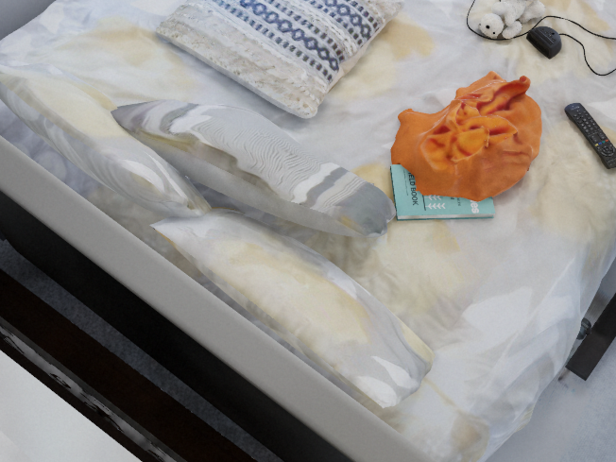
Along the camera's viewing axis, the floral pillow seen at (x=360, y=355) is 1.58 m out.
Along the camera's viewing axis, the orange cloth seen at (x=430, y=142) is 2.03 m out.
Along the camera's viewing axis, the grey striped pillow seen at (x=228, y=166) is 1.80 m out.
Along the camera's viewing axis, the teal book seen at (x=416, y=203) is 2.02 m out.
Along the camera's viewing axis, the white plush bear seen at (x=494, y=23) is 2.30 m out.
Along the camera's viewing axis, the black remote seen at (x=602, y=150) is 2.12 m out.
